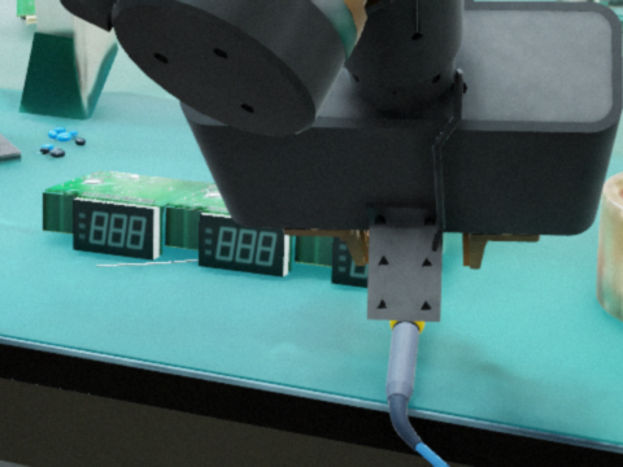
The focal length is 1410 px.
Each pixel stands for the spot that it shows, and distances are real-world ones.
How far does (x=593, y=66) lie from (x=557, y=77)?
0.012m

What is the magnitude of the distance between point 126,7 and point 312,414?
1.048 feet

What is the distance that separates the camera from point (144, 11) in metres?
0.301

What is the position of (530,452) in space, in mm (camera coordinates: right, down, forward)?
(87, 87, 562)

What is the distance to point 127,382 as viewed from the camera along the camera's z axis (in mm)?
627

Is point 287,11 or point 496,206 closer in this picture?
point 287,11

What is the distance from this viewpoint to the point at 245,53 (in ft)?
0.974

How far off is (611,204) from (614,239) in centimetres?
1.6

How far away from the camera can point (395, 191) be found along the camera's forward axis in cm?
49.7

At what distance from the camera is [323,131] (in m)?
0.457

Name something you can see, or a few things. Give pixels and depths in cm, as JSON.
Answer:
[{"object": "green circuit board", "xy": [200, 215], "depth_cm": 70.1}, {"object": "soldering iron", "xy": [409, 337], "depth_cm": 58.9}]

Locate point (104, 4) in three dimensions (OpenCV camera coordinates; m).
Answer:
(-0.046, -0.051, 0.313)

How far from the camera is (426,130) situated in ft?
1.479

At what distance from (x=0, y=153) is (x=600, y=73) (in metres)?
0.499

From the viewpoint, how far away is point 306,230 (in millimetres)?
546

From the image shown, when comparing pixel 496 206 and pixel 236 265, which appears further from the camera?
pixel 236 265

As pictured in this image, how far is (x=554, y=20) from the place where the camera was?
1.514 feet

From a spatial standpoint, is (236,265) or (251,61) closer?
(251,61)
